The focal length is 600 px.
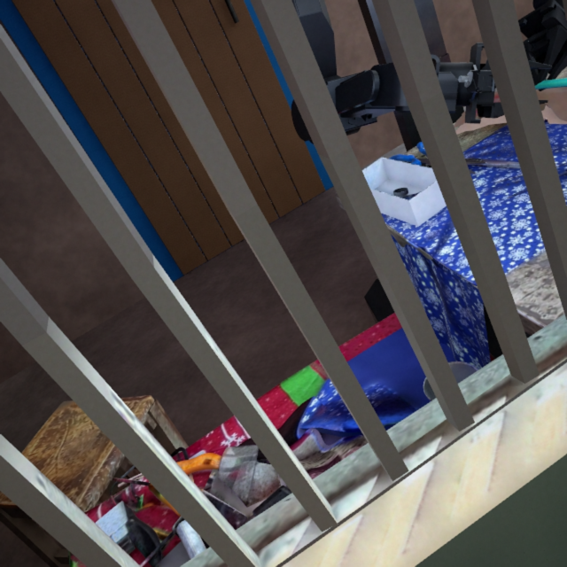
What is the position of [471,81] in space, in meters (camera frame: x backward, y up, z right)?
(-0.740, 0.247, 0.231)

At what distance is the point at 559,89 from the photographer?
1.103 metres

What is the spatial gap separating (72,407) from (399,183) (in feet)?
4.009

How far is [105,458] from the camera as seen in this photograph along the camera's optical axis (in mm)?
1549

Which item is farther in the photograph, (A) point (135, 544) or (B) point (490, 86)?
(A) point (135, 544)

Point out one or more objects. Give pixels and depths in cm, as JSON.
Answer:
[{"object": "plastic bag", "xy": [246, 473], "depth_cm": 93.2}]

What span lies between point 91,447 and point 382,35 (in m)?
1.250

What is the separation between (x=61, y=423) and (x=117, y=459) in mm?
298

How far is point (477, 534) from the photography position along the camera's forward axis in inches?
20.13

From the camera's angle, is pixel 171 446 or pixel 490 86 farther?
pixel 171 446

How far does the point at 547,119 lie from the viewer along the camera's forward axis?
105.7cm

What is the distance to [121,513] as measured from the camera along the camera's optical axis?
979 millimetres

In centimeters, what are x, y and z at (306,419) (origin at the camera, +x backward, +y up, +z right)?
(-98.2, -22.1, 3.8)

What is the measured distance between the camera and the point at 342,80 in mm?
1006

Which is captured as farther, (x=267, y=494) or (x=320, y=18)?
(x=320, y=18)

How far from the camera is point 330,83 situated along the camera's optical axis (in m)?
1.001

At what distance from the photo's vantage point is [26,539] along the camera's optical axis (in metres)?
1.674

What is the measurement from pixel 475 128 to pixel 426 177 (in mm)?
198
